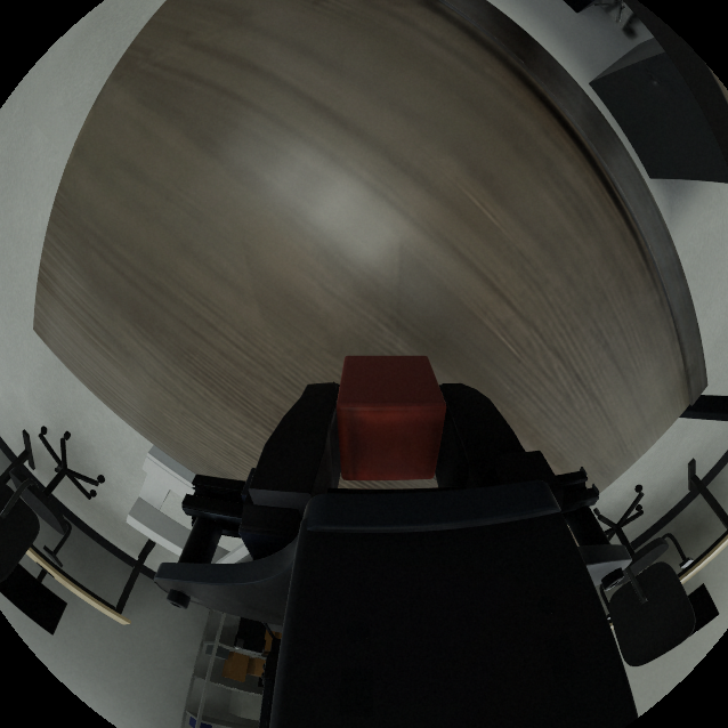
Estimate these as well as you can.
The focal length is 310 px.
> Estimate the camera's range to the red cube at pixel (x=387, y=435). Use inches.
3.2 in
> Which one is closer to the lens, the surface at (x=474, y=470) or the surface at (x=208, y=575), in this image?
the surface at (x=208, y=575)
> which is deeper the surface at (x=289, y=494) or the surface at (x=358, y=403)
the surface at (x=358, y=403)
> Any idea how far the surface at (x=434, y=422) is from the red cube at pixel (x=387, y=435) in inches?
0.5 in
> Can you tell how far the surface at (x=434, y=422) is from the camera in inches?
3.1 in
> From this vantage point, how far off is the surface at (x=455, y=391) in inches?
3.5 in
